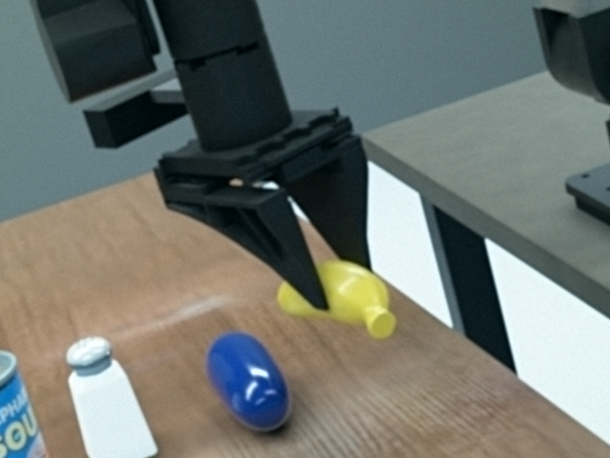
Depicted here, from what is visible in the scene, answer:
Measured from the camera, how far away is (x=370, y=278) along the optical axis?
92.2 centimetres

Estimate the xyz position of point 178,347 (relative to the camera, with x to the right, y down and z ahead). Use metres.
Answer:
(-0.087, 0.082, 1.124)

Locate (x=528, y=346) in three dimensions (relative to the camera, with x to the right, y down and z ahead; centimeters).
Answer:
(38.4, 20.2, 279.6)

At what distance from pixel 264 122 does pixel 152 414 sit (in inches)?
8.60

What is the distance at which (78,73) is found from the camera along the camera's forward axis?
2.908 ft

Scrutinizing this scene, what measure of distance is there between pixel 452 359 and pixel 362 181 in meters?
0.128

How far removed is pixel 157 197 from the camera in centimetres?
149.5

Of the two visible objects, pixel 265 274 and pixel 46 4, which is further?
pixel 265 274

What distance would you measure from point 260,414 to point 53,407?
0.205m

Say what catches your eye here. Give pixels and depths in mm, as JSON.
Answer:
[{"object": "white salt shaker", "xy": [102, 413], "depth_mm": 955}]

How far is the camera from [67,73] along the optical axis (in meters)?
0.884

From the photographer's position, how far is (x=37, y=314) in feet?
4.167

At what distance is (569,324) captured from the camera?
111.63 inches

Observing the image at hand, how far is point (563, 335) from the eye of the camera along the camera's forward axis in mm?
2801

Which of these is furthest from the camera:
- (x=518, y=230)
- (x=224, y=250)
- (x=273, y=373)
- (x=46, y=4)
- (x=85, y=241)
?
(x=85, y=241)

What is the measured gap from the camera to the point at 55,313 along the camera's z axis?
1262 millimetres

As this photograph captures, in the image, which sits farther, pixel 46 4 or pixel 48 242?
pixel 48 242
